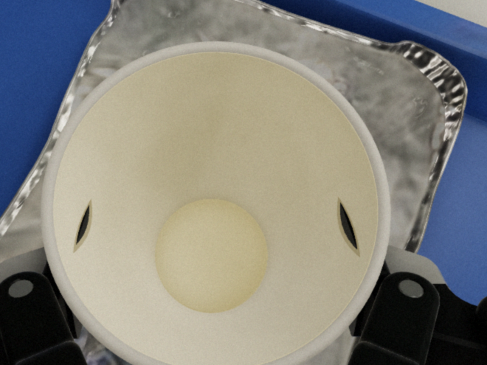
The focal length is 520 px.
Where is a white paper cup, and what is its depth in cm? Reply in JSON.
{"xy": [223, 198], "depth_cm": 22.2}
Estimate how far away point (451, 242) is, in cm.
23.3
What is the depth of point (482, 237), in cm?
23.4
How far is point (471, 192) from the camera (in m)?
0.24
